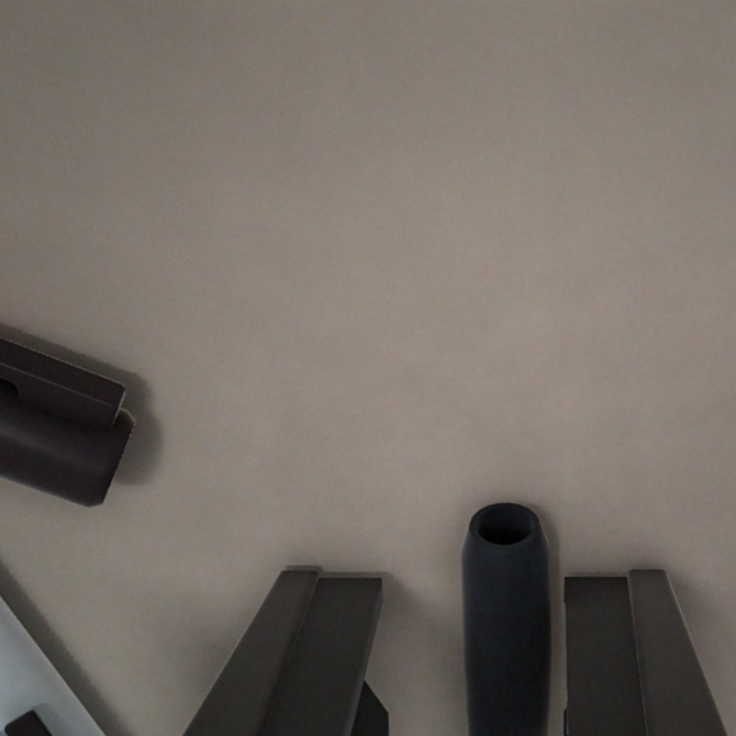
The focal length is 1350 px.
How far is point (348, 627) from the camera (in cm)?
14.8
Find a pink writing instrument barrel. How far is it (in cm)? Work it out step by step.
Pixel: (54, 414)
Endpoints: (19, 484), (65, 362)
Span in the image = sqrt((65 - 19)^2 + (484 - 362)^2) = 130 px
Real span: about 1.4 cm
Distance = focal length * real span / span in the image = 1350 * 1.4 / 130 = 14.5 cm
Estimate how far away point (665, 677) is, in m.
0.136
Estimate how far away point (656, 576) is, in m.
0.158
